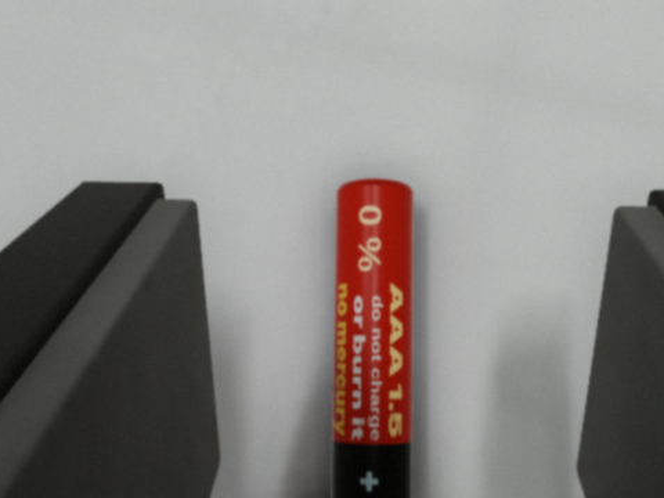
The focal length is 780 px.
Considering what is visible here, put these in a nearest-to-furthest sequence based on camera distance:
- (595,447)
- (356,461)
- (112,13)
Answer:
(595,447) < (356,461) < (112,13)

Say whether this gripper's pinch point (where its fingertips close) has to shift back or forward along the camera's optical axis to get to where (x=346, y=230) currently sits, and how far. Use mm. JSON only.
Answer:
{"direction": "forward", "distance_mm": 32}

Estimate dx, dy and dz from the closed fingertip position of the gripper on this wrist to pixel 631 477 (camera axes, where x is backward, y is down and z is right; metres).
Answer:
(0.012, 0.008, 0.016)

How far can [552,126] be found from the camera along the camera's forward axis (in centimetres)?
10.9

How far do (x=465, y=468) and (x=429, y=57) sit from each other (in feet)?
0.188

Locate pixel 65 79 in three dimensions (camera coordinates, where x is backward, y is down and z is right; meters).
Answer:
(-0.115, -0.024, -0.038)

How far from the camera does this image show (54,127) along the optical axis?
0.374ft

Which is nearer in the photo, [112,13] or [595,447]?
[595,447]

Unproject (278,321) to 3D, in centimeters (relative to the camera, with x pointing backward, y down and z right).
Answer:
(-10.8, 1.0, -0.7)

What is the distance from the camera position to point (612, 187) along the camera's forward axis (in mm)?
107

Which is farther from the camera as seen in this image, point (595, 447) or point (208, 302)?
point (208, 302)

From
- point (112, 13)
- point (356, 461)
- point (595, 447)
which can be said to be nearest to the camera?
point (595, 447)

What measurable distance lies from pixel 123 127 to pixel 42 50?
0.056ft

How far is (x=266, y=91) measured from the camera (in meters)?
0.113

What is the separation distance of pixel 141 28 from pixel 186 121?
0.051 feet

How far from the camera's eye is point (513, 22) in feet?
0.366

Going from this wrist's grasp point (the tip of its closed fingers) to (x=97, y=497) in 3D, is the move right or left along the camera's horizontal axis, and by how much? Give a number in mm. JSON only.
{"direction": "left", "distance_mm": 19}

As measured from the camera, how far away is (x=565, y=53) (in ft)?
0.362

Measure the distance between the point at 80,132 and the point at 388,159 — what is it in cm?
4.4

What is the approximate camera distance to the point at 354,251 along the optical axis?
99 mm

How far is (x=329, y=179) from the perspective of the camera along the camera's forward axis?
11.0 centimetres

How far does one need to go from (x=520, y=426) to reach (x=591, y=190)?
0.034 metres

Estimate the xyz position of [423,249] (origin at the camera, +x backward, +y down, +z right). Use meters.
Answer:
(-0.108, 0.000, 0.013)

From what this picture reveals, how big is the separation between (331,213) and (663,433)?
0.217ft

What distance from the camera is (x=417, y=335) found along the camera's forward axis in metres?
0.106

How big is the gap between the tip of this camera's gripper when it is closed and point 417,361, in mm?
39
